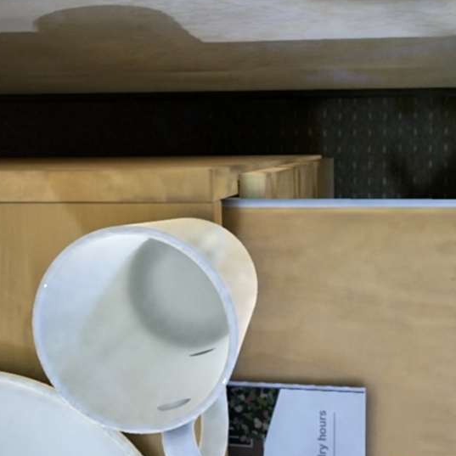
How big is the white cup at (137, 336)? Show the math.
True span ≈ 9.5 cm
Opposite edges: (119, 430), (161, 220)
Span in pixels = sqrt((161 - 119)^2 + (430 - 220)^2) = 214 px
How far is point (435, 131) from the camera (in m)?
1.059
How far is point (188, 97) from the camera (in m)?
1.088
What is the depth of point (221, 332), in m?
0.365
